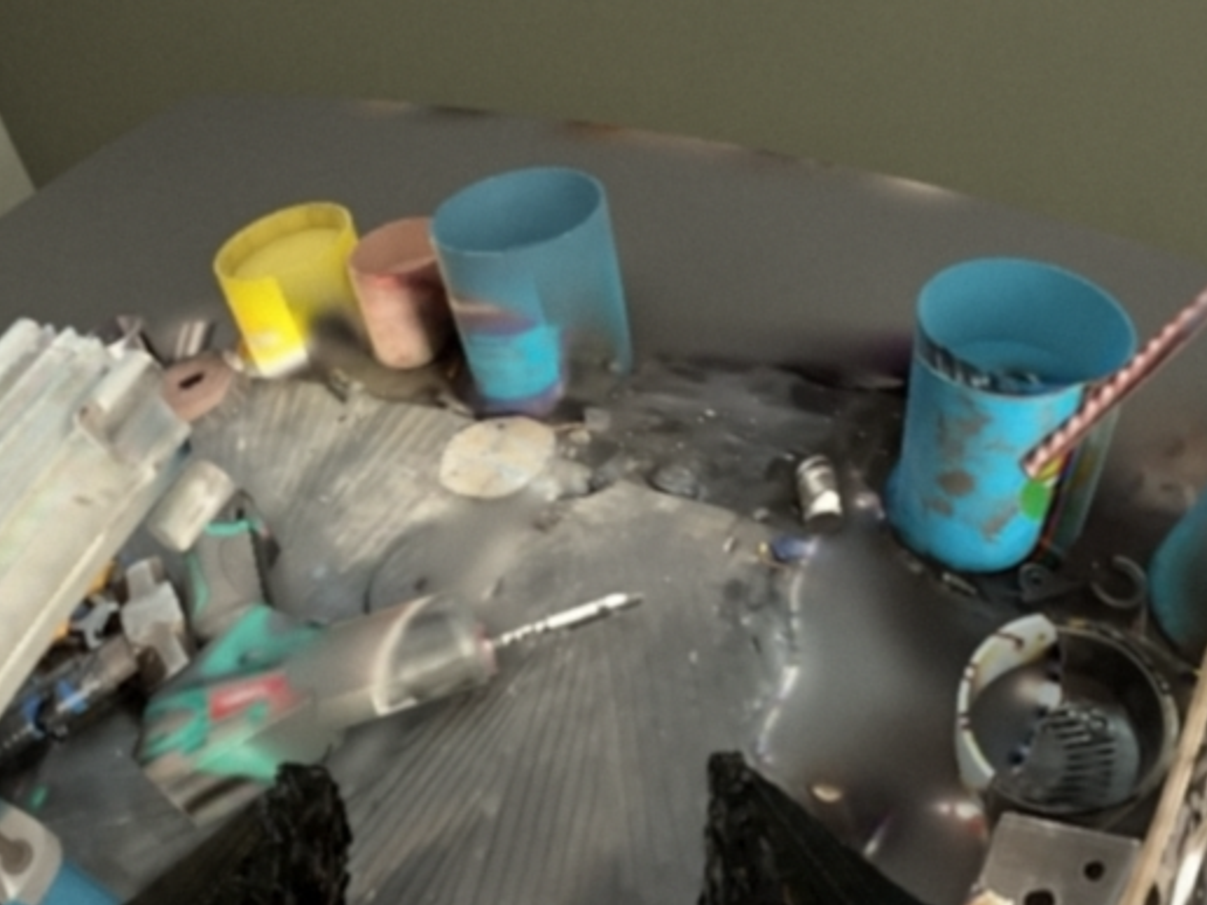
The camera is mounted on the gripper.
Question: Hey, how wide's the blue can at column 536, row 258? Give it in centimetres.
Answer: 10.2cm

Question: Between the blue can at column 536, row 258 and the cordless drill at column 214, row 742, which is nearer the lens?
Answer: The cordless drill

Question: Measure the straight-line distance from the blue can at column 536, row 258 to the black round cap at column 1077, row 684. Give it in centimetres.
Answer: 34.9cm

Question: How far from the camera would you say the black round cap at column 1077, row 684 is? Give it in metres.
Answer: 0.372m

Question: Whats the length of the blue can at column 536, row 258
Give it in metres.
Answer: 0.160m

